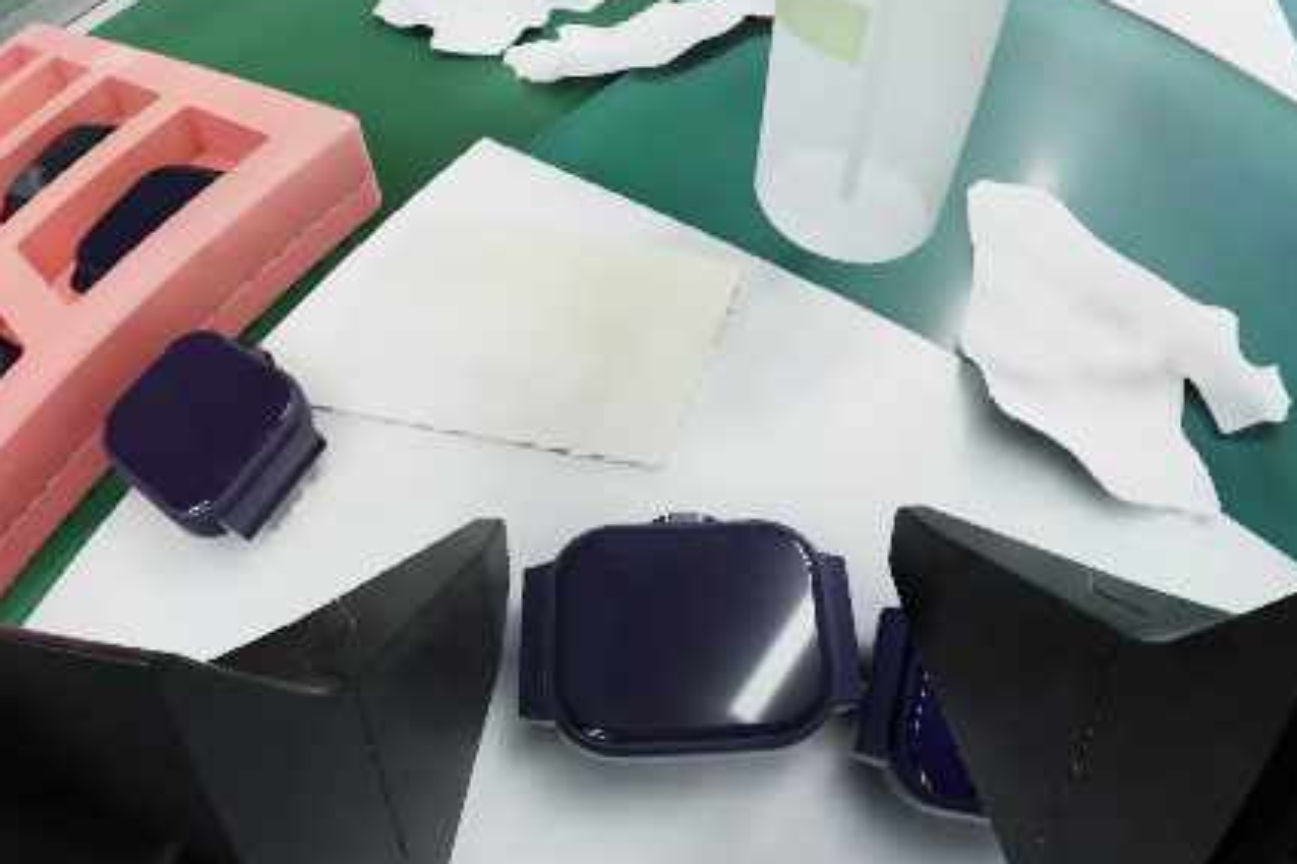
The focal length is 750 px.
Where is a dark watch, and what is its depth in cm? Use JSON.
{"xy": [688, 685], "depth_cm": 11.9}
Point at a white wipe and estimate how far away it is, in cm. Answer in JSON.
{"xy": [1060, 364], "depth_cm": 17.3}
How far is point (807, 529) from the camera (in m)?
0.151
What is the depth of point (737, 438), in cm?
16.4
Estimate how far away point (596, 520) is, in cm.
15.3
